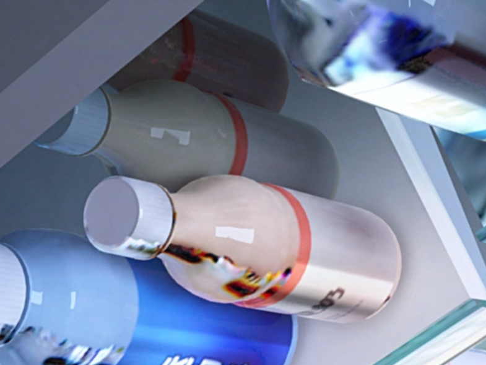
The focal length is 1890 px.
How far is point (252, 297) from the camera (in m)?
0.808
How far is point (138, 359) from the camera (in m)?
0.813
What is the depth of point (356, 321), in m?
0.882
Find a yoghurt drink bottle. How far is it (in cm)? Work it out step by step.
Pixel: (353, 266)
Edge pixels: (231, 302), (253, 180)
Apparent size = sqrt((253 - 231)^2 + (302 - 180)^2) = 124 px
Physical size ≈ 5.2 cm
Depth = focal length * physical size / apparent size = 1890 * 5.2 / 124 = 79.3 cm
